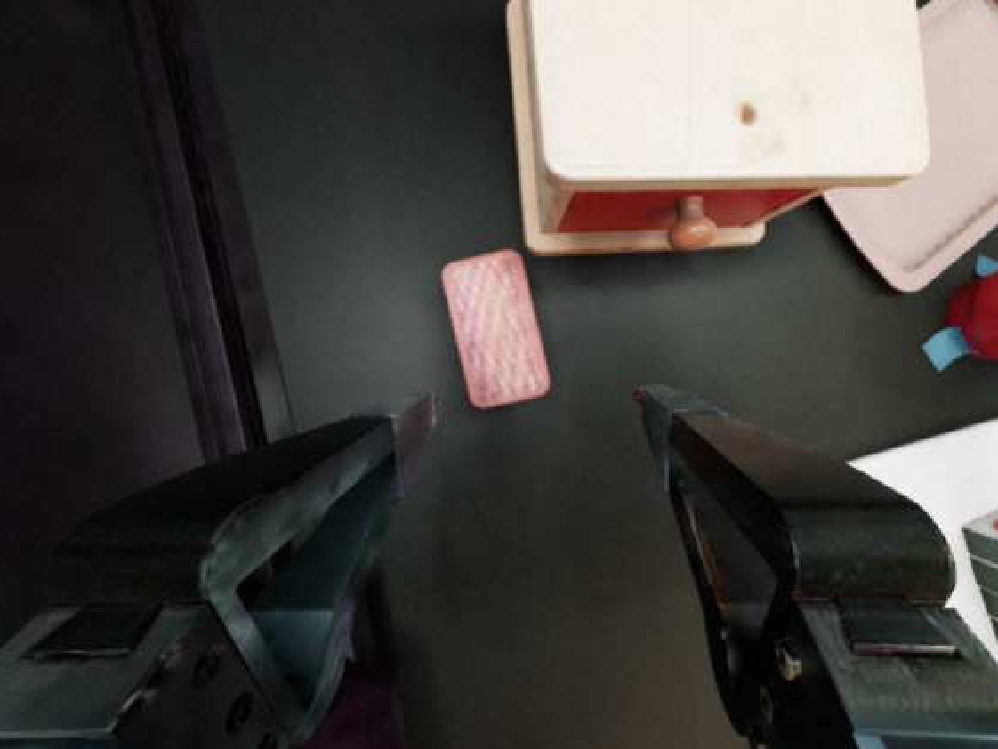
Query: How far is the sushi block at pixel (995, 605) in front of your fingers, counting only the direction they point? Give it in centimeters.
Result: Still 4.3 centimeters.
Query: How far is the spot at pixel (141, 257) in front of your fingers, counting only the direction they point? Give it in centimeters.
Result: Still 10.2 centimeters.
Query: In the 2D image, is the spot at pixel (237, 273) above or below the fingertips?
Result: In the 2D image, the spot at pixel (237, 273) is above the fingertips.
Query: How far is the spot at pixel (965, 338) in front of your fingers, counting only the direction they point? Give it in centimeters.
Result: Still 13.5 centimeters.
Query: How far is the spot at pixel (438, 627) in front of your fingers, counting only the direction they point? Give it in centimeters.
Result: Still 1.7 centimeters.
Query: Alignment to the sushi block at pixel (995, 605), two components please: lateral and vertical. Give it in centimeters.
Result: Just 29.2 centimeters to the right and 20.3 centimeters down.
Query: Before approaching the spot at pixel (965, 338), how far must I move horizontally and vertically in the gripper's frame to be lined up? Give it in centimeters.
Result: The in-plane displacement from the gripper axis to the spot at pixel (965, 338) amounts to 28.1 centimeters to the right and 5.4 centimeters down.
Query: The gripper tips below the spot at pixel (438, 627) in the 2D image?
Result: No.
